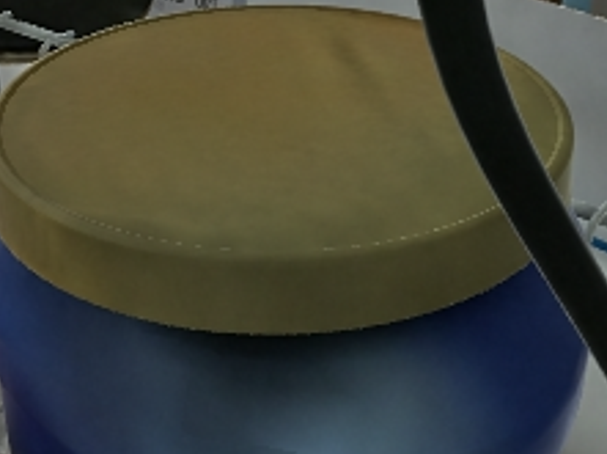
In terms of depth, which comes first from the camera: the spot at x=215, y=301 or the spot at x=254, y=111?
The spot at x=215, y=301.
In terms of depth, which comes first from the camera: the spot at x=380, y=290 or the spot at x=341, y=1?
The spot at x=380, y=290.
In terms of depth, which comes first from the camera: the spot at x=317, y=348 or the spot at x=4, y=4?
The spot at x=317, y=348.
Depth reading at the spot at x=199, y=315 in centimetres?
19.8 centimetres.
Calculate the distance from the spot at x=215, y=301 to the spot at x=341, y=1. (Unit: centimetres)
38.8 centimetres.
